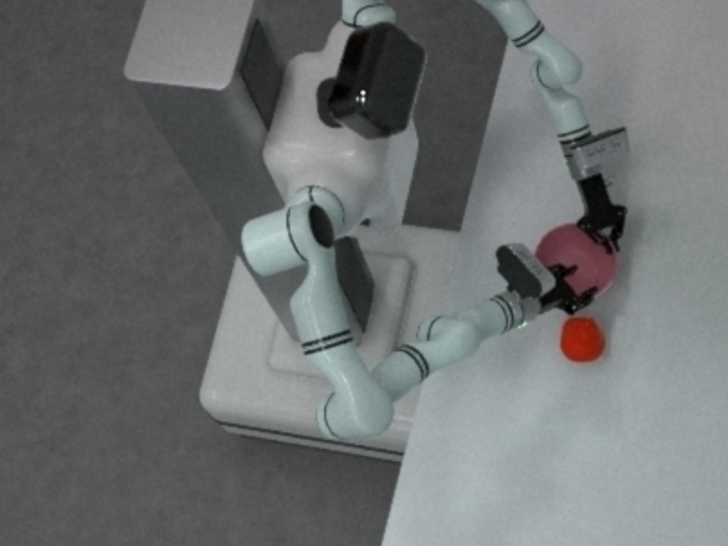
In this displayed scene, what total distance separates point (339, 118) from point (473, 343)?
37.8 centimetres

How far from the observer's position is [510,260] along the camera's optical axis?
1.914 m

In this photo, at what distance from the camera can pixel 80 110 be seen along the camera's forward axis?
137.97 inches

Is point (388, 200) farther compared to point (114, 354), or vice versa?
point (114, 354)

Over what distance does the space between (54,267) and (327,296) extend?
1763mm

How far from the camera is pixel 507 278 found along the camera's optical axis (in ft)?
6.328

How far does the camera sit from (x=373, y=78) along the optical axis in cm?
173.3

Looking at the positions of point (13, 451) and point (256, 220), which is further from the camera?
point (13, 451)

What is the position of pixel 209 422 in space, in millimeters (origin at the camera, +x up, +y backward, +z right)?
(-359, -3103, -370)

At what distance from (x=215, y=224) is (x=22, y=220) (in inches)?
20.72

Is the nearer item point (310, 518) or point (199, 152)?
point (199, 152)

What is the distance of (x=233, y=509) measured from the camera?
301.4 cm

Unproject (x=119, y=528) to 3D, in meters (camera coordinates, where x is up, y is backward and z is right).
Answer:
(-0.598, -3.040, -0.571)

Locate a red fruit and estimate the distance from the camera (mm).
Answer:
(579,341), 2172 mm

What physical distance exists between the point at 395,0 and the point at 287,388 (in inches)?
49.12

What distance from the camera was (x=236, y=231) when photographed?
2218 millimetres

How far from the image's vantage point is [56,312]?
3282 mm

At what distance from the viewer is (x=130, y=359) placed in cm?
320.0
